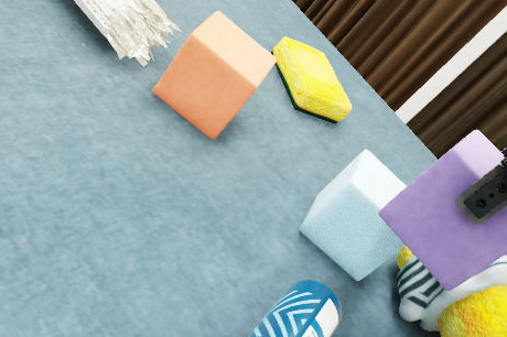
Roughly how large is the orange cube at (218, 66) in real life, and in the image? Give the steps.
Physical span ≈ 9.4 cm
Edge pixels: (180, 114), (245, 34)
Apparent span = sqrt((245 - 180)^2 + (114 - 34)^2) = 103 px
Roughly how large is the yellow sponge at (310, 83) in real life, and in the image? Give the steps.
Physical span ≈ 11.1 cm
Edge pixels: (287, 37), (330, 122)
Apparent span = sqrt((330 - 287)^2 + (122 - 37)^2) = 95 px
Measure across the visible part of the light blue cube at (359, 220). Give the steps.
Physical span ≈ 9.4 cm
Edge pixels: (326, 254), (400, 180)
Apparent span = sqrt((400 - 326)^2 + (254 - 180)^2) = 105 px
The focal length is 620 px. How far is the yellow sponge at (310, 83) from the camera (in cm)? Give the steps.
Distance from the camera = focal length * physical span / apparent span = 620 * 11.1 / 95 = 72.4 cm
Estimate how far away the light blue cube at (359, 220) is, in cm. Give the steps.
Distance from the camera = focal length * physical span / apparent span = 620 * 9.4 / 105 = 55.5 cm
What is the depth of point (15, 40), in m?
0.48
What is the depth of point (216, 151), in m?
0.54
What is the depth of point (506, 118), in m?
0.85
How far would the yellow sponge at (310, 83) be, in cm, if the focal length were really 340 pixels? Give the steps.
Distance from the camera = focal length * physical span / apparent span = 340 * 11.1 / 95 = 39.7 cm
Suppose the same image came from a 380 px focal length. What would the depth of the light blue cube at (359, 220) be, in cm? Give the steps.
Distance from the camera = focal length * physical span / apparent span = 380 * 9.4 / 105 = 34.0 cm
